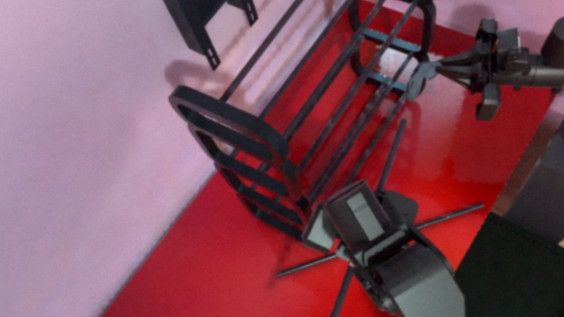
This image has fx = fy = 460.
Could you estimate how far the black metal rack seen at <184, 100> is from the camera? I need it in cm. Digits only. 60.2
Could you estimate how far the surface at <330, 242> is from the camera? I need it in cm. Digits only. 62.2
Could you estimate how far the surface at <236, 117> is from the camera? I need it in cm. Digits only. 56.9
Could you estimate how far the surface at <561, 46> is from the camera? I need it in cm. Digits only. 73.8
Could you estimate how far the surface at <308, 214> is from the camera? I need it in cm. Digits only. 79.1
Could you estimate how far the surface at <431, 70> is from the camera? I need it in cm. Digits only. 85.8
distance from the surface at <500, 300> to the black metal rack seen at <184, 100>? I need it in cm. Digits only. 98.1
